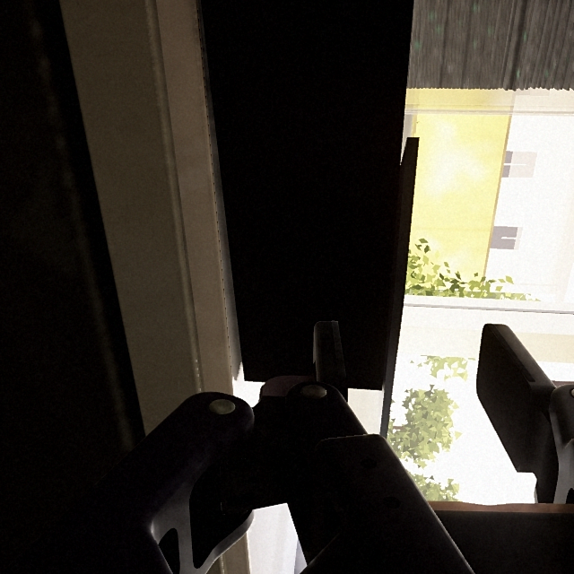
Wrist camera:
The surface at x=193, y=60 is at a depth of eighteen centimetres.
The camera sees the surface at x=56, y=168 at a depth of twenty-one centimetres.
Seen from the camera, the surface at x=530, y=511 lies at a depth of nine centimetres.
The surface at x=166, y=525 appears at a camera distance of ten centimetres.
